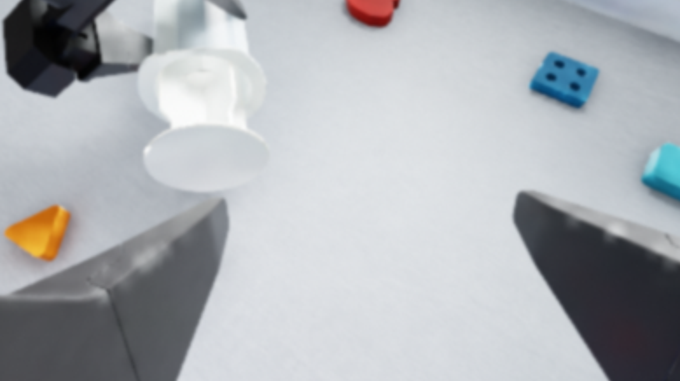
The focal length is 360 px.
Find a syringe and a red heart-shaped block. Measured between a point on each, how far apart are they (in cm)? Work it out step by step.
Syringe: at (201, 156), depth ≈ 21.4 cm
Red heart-shaped block: at (367, 11), depth ≈ 37.6 cm
Difference across the image ≈ 19.6 cm
Depth difference = 37.6 − 21.4 = 16.2 cm
Distance = √(difference across the image² + depth difference²) = √(19.6² + 16.2²) = 25.4 cm
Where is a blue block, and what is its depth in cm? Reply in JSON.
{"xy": [560, 77], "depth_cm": 32.6}
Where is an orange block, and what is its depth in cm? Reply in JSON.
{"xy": [46, 245], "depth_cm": 26.1}
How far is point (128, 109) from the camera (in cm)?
34.0
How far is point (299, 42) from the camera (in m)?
0.376
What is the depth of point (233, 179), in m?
0.242
